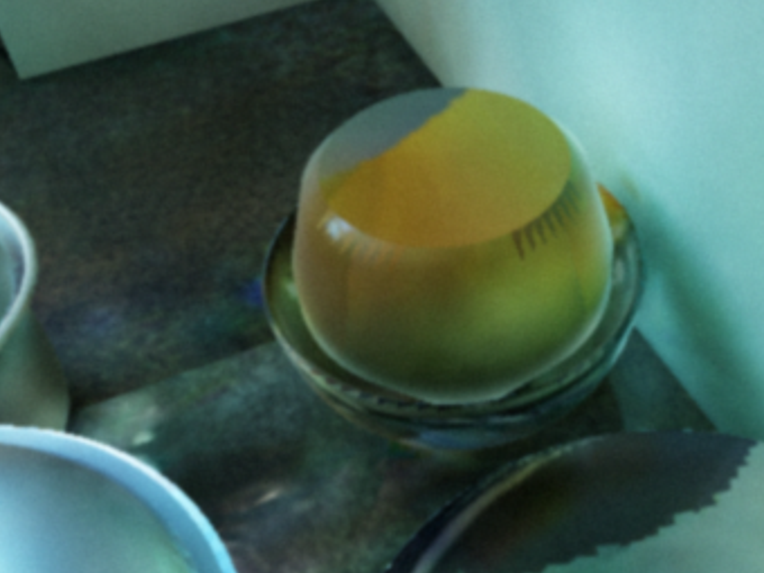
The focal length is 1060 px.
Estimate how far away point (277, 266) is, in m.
0.551
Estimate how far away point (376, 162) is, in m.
0.494
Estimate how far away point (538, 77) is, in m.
0.618
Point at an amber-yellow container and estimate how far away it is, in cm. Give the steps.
Position in the image: (459, 252)
Endpoints: (294, 246), (613, 246)
Apparent size = 613 - 294 = 319 px
Actual size ≈ 15.1 cm
Depth = focal length * actual size / apparent size = 1060 * 15.1 / 319 = 50.2 cm
